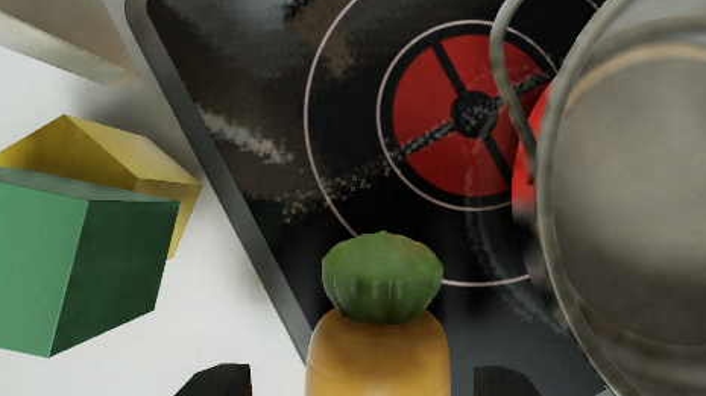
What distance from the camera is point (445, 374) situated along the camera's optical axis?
0.402ft

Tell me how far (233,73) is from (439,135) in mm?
68

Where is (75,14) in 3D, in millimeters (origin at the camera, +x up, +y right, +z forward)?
(51, -76, 141)

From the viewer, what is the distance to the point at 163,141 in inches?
6.46

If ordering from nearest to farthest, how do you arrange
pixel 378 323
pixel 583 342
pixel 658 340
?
pixel 583 342, pixel 378 323, pixel 658 340

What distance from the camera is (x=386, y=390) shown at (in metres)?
0.113

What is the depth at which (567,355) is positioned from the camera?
0.483ft

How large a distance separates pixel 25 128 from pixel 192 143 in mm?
56

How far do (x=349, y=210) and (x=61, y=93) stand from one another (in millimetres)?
102

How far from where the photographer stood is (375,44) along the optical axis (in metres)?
0.155

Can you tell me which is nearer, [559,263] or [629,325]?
[559,263]

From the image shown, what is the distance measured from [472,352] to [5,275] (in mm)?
118

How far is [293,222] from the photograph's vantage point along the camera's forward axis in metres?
0.156

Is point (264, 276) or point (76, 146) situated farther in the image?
point (264, 276)

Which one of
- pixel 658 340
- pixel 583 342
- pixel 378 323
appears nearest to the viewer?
pixel 583 342

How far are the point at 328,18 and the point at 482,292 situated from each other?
99 millimetres

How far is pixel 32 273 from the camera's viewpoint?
8.6 cm

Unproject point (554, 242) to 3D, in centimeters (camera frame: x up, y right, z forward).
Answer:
(-0.9, 4.2, 9.9)

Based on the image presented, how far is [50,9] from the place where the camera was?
0.128 metres

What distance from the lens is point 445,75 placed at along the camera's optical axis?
0.500ft

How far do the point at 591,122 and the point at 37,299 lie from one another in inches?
5.71

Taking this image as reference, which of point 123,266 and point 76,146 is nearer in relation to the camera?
point 123,266

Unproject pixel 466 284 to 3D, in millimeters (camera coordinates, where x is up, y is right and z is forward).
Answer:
(-27, 35, 150)
